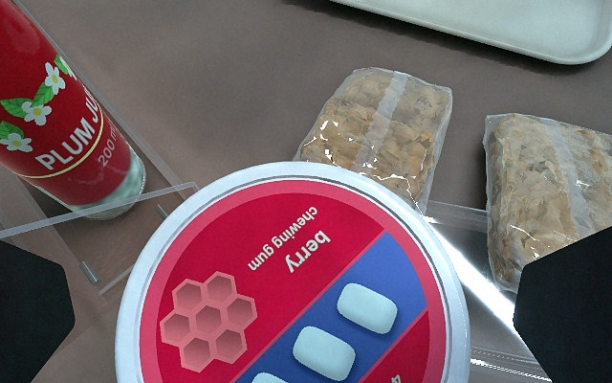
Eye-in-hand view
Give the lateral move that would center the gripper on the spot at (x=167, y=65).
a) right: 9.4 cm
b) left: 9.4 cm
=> b) left: 9.4 cm
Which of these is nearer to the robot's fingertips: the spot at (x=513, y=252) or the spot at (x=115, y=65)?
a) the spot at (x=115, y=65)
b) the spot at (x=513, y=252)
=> b) the spot at (x=513, y=252)
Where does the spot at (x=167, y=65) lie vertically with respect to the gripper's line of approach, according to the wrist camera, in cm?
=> up: 1.8 cm
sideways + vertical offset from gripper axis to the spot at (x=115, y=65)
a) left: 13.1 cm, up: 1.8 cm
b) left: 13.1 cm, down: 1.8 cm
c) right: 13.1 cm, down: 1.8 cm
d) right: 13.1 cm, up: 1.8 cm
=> a) left: 13.1 cm, up: 1.8 cm
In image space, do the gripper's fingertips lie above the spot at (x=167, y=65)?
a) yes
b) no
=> b) no
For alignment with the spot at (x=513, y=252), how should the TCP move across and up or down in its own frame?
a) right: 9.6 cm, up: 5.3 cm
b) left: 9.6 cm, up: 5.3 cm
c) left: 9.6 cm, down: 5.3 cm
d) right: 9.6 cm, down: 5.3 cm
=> d) right: 9.6 cm, down: 5.3 cm
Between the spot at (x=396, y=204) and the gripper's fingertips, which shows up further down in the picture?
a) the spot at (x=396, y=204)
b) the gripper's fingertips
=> b) the gripper's fingertips
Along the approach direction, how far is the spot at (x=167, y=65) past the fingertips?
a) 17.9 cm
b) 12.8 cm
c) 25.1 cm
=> c) 25.1 cm
